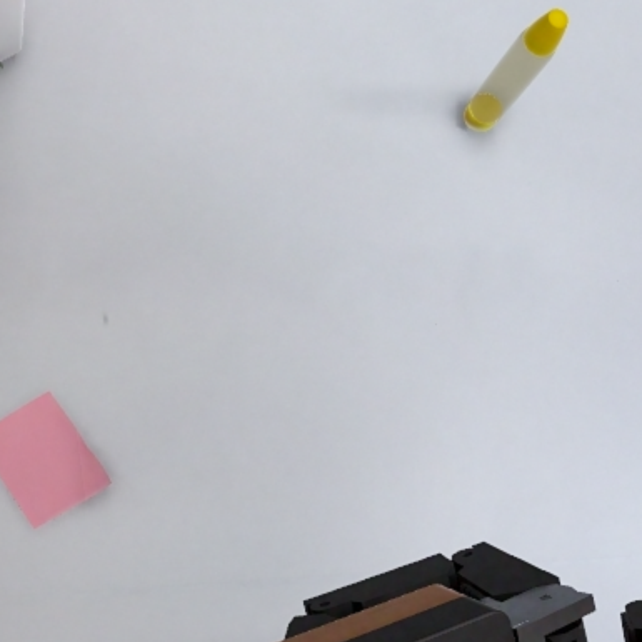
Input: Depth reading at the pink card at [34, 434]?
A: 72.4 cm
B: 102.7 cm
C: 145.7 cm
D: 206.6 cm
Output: A: 72.4 cm
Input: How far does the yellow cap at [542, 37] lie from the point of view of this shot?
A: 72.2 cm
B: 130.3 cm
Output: A: 72.2 cm
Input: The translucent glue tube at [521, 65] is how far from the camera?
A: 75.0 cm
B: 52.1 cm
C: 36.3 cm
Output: A: 75.0 cm
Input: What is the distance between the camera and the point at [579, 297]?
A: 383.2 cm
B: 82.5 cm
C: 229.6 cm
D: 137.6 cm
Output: B: 82.5 cm
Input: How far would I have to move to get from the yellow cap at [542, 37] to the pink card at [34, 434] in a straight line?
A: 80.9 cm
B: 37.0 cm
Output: B: 37.0 cm
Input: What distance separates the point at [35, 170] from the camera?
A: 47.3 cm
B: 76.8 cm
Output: B: 76.8 cm
